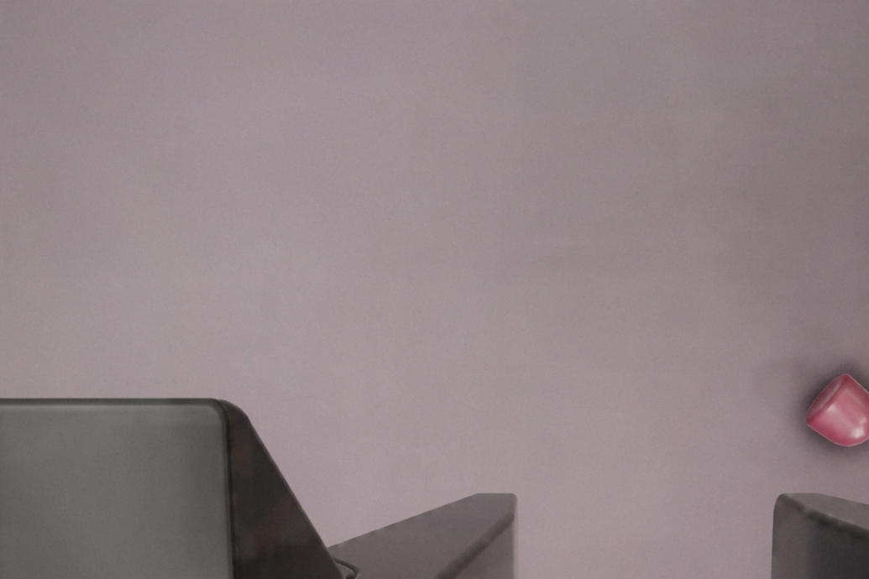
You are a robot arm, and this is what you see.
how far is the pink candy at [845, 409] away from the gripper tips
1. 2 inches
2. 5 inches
2. 5 inches
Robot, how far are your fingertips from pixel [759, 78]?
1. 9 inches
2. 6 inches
2. 6 inches
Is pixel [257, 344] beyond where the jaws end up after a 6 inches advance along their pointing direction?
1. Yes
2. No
2. No
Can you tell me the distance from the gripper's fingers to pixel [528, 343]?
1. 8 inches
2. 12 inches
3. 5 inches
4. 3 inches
3. 5 inches
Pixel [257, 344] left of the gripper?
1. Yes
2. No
1. Yes
